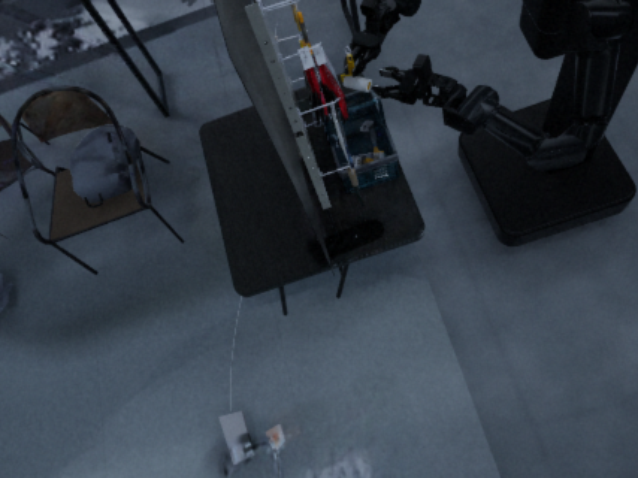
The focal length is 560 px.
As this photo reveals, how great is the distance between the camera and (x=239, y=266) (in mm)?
1923

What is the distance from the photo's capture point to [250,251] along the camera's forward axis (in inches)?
76.30

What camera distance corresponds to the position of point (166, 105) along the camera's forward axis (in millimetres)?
3189

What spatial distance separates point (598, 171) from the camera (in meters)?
2.36

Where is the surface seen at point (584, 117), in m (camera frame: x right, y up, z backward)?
(0.650, 0.298, -1.386)

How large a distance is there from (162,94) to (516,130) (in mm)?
2342

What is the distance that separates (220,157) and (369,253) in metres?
0.70

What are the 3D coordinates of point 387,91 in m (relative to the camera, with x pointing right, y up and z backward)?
(0.195, 0.418, -1.592)

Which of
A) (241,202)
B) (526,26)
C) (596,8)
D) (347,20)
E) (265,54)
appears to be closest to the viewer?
(265,54)

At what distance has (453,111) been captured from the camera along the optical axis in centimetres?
147.8

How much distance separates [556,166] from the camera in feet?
4.61

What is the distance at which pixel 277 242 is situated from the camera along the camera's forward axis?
6.341 ft

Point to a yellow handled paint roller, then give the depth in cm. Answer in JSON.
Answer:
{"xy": [360, 84], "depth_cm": 172.6}

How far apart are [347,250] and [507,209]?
0.87 metres

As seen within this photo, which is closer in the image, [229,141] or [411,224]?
[411,224]

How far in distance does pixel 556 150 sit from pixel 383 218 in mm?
642

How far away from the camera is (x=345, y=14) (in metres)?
3.20

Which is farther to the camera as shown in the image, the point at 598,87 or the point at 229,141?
the point at 229,141
